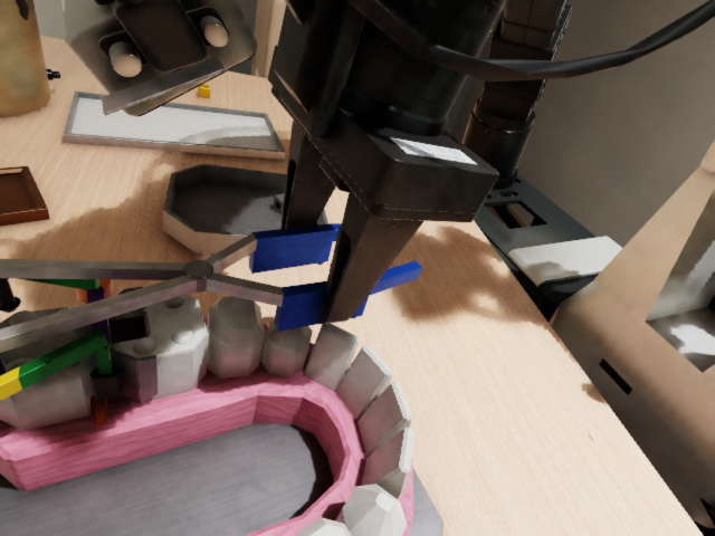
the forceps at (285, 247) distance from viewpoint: 22.0 cm.
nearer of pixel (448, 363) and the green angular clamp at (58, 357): The green angular clamp at (58, 357).
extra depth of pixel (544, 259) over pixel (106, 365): 29.3 cm.
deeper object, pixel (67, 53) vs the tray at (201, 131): Pixel (67, 53).
